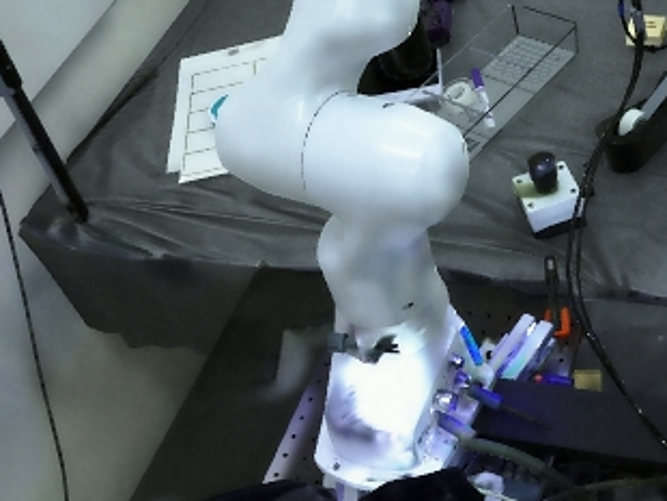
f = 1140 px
Q: If you measured from the camera, how much farther would the tape dispenser near <663, 104> be than point <351, 390>? I need it in feet.
A: 1.1
Q: Let me know how far beyond point <549, 456> point <211, 216> sits along the viewing direction. I need it in feet.
A: 1.5
Q: distance from camera to point <231, 422>? I need it in feet.
A: 4.6
Q: Could you estimate how far point <467, 248> is from the camera? I need it in feet.
A: 4.8
Q: What's the distance from my viewpoint to point <358, 478>? I need it in feet.
A: 3.9
Q: does the camera sit more than 10 feet from point <95, 153>
Return a boolean.
A: False
Q: Measure point <351, 390> to the tape dispenser near <663, 104>, straight line. I need it in feet.
A: 2.1
